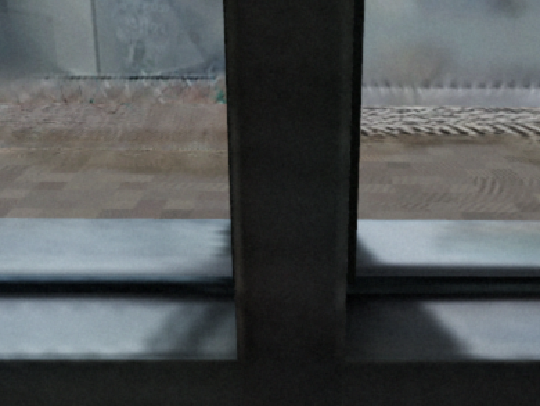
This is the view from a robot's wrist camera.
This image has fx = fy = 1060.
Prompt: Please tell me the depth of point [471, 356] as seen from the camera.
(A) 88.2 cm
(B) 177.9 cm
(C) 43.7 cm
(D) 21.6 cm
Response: (C)

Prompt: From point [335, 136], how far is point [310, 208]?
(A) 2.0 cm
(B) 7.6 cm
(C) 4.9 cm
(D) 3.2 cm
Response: (D)

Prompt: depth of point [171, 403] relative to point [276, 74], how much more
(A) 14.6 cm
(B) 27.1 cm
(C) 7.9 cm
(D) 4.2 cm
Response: (C)

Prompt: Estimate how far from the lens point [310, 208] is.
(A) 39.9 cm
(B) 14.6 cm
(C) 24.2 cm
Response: (A)

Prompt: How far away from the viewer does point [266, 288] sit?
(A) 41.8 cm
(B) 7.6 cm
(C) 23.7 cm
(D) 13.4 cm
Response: (A)

